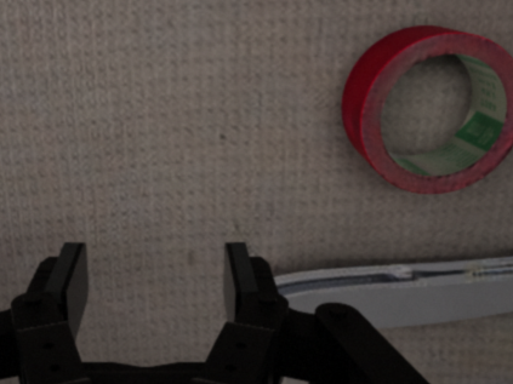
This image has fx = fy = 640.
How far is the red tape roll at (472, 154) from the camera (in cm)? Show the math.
Physical size ≈ 10.0 cm
Edges: (412, 192), (452, 29)
Size in the image = sqrt((452 - 412)^2 + (192 - 29)^2) = 168 px
Depth = focal length * physical size / size in the image = 640 * 10.0 / 168 = 38.1 cm
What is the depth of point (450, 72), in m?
0.42
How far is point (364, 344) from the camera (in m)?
0.15
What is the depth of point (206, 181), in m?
0.44
